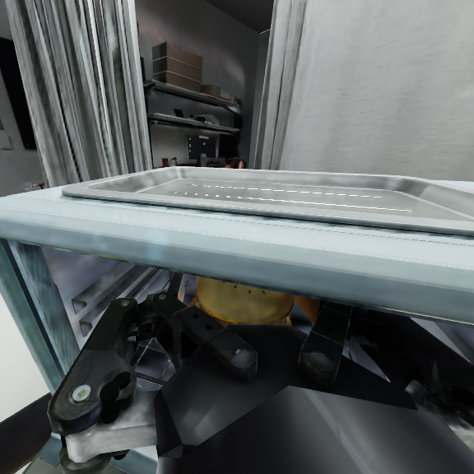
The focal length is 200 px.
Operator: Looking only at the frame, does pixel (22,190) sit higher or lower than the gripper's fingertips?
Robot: higher
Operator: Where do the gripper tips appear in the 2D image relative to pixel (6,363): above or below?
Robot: above
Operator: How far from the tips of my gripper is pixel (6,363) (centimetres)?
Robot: 28.2cm
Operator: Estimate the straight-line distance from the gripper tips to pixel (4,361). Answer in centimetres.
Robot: 28.6cm
